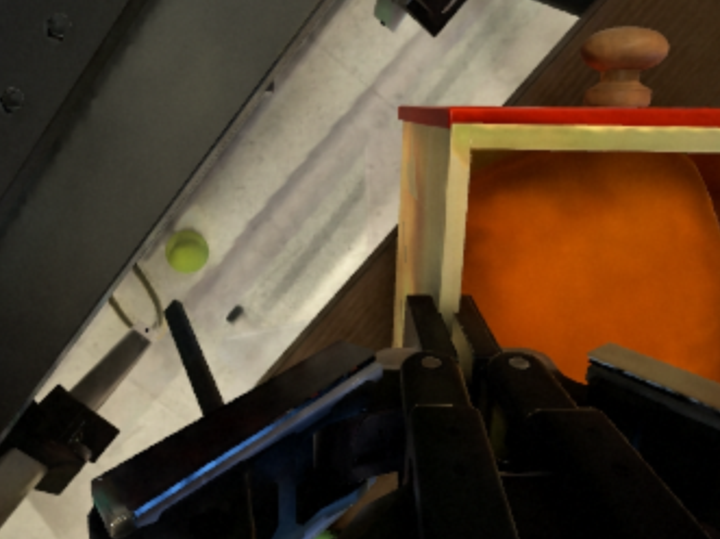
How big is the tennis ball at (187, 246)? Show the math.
Physical size: about 6.4 cm
Opposite edges: (187, 230), (187, 273)
Size in pixels = 273 - 230 = 43 px
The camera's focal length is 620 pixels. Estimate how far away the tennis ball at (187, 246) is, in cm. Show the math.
Distance = focal length * physical size / size in pixels = 620 * 6.4 / 43 = 92.3 cm
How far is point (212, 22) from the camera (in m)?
0.184
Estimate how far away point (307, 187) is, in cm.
93.8
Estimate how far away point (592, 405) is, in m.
0.121
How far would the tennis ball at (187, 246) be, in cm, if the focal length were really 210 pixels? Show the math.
Distance = focal length * physical size / size in pixels = 210 * 6.4 / 43 = 31.3 cm
